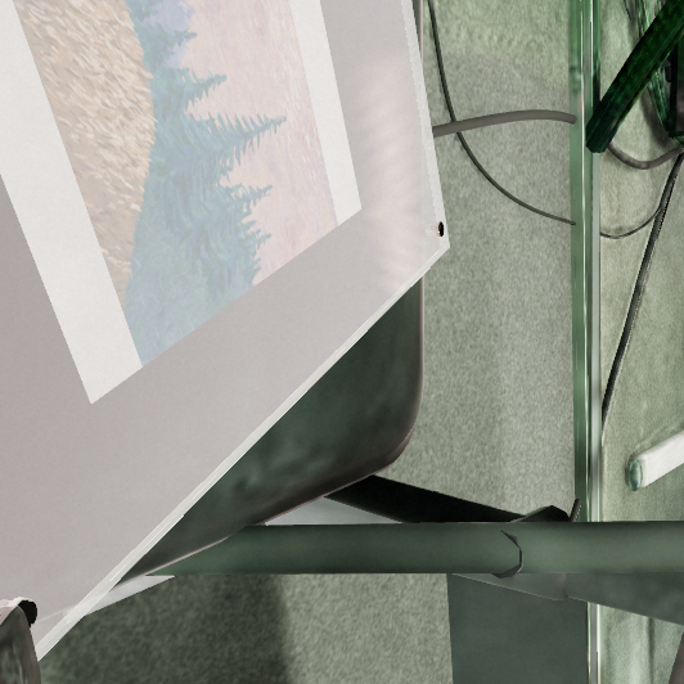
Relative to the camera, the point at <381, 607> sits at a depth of 110.4cm.
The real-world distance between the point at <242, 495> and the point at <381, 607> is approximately 80.6cm.
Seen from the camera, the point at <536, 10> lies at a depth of 132.8cm.
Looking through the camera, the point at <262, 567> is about 37.0cm away.
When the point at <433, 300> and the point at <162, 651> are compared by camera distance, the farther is the point at <433, 300>.
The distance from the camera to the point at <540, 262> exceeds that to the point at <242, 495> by 101.5cm.
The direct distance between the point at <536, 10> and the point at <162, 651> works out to 105.8cm.
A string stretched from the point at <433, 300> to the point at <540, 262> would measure 29.4cm.
